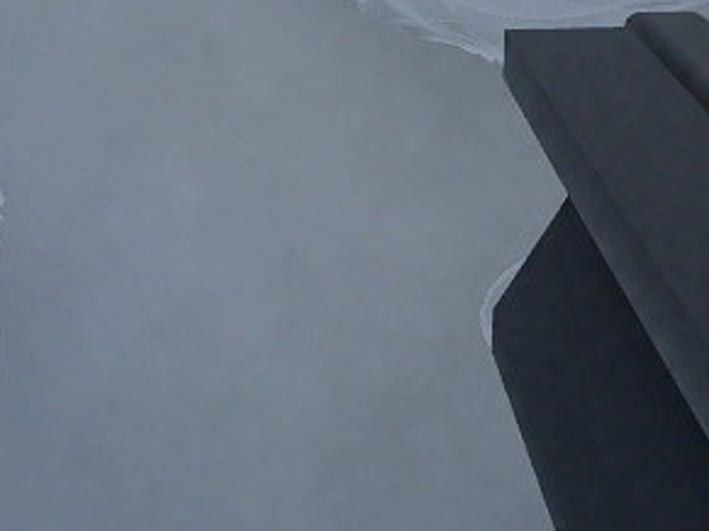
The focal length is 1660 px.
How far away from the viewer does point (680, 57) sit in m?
0.092

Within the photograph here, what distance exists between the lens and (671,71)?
0.092 metres

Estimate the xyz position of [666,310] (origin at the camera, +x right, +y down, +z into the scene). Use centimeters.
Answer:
(1.2, 0.2, 6.5)

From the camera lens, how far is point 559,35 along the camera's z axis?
0.329 ft

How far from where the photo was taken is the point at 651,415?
81 millimetres

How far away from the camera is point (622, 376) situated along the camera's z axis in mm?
86

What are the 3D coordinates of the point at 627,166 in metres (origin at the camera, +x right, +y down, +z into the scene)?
(0.013, -0.005, 0.077)

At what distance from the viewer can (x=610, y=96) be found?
0.289 ft

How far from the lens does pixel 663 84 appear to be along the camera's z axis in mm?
90

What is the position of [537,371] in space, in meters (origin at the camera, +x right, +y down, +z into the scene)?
(0.011, 0.006, 0.097)

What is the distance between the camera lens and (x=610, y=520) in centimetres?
8.0

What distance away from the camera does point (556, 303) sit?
0.325 ft
